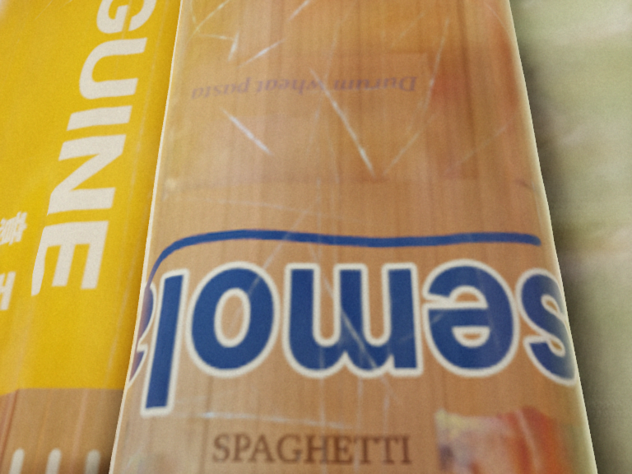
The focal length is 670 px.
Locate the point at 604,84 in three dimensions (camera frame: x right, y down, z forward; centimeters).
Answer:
(5.9, -3.1, 13.6)

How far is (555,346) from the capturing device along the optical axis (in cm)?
9.5

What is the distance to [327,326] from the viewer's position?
3.73 inches

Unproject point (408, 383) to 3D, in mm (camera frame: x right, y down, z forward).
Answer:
(12, 20, 90)

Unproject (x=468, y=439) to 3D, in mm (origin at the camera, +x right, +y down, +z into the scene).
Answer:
(20, 26, 86)

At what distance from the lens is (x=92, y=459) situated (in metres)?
0.10

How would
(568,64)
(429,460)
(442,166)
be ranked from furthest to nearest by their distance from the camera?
(568,64)
(442,166)
(429,460)

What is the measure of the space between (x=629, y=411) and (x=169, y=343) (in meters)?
0.07

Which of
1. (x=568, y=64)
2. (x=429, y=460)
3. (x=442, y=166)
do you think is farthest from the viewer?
(x=568, y=64)

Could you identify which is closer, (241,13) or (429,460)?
(429,460)

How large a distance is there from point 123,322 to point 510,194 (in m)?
0.07

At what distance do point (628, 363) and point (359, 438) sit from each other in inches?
2.00

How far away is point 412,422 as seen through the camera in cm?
8.7

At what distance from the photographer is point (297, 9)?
0.411ft

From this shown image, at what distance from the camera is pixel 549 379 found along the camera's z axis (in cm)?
9.1

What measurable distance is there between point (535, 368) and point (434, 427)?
0.02 metres

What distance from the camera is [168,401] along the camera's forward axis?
0.09 m

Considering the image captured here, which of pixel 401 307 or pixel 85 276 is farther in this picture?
pixel 85 276

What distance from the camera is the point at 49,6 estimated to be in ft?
0.56

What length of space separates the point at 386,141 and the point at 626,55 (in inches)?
2.47

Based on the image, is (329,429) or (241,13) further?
(241,13)

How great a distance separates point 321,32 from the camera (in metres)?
0.12

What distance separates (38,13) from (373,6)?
0.311 ft
